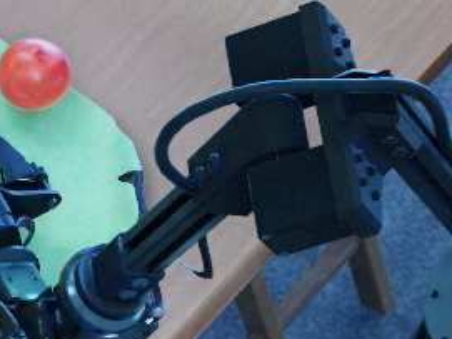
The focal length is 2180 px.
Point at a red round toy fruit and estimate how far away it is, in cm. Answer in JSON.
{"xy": [27, 62], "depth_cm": 131.9}
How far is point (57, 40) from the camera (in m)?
1.377
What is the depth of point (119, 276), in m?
1.087
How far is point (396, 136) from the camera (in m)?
0.960
